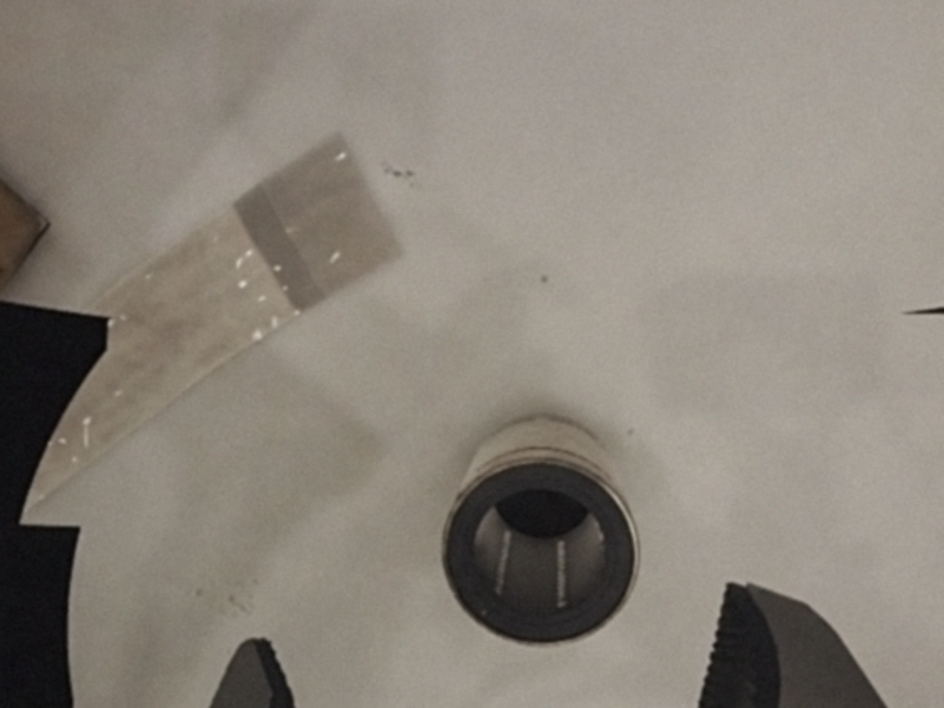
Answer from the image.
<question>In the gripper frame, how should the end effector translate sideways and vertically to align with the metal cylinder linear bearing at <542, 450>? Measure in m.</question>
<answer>right: 0.017 meters and down: 0.017 meters</answer>
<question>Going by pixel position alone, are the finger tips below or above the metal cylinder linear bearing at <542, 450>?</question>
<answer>below</answer>
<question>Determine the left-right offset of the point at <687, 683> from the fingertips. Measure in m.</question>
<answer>right: 0.076 meters</answer>
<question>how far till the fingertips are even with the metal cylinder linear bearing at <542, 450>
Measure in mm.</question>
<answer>80 millimeters</answer>
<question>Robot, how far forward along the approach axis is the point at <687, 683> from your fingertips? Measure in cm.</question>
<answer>9.3 centimeters</answer>
